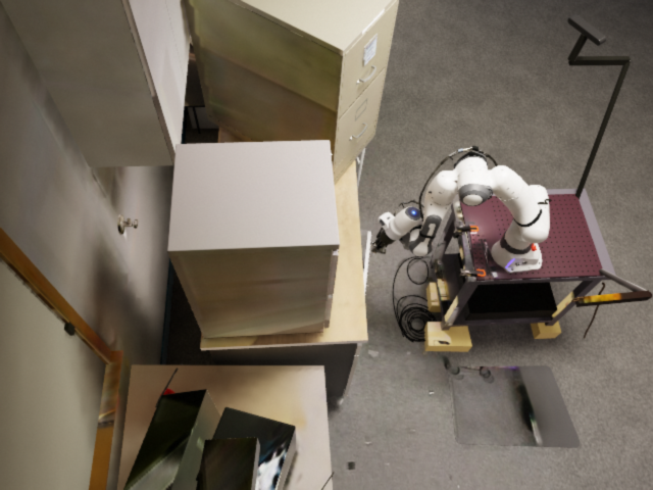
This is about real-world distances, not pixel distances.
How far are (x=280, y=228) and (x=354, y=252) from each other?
2.605 feet

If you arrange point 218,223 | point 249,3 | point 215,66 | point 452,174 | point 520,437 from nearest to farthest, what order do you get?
point 218,223, point 249,3, point 452,174, point 215,66, point 520,437

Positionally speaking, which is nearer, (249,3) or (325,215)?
(325,215)

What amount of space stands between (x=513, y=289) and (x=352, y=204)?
110.4cm

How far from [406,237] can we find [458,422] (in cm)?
107.1

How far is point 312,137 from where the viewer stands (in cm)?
224.2

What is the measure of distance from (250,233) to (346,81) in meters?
0.737

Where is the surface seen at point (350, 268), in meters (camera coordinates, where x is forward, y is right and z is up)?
(2.264, 0.098, -0.098)

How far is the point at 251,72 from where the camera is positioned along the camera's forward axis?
2.157 m

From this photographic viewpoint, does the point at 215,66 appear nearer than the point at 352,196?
Yes

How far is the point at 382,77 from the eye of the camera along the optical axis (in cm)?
226.8

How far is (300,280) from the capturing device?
1.714 metres

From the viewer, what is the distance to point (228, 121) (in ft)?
8.310

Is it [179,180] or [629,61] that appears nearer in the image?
[179,180]

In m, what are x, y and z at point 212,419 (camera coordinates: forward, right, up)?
(1.946, -0.401, -0.613)

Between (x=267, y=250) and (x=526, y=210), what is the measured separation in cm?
108.7

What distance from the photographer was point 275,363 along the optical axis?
233.2cm

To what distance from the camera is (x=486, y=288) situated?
293.6cm

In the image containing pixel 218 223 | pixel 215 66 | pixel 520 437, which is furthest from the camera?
pixel 520 437

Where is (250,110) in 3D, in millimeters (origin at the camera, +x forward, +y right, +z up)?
(2358, -325, 573)

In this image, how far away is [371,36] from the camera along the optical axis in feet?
6.361

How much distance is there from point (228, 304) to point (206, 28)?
1.071 metres

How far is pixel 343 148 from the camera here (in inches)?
90.92
